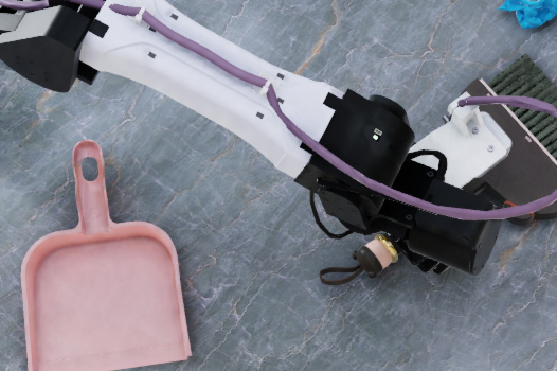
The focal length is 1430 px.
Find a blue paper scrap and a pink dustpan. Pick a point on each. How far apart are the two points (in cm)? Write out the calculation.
Blue paper scrap: at (549, 0), depth ≈ 134.9 cm
Pink dustpan: at (95, 322), depth ≈ 127.1 cm
Offset in the image plane ≈ 50.8 cm
Depth offset = 134.9 − 127.1 = 7.8 cm
Straight-line distance = √(offset in the image plane² + depth offset²) = √(50.8² + 7.8²) = 51.4 cm
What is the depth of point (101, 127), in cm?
133.3
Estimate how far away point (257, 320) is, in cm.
127.7
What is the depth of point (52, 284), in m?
1.280
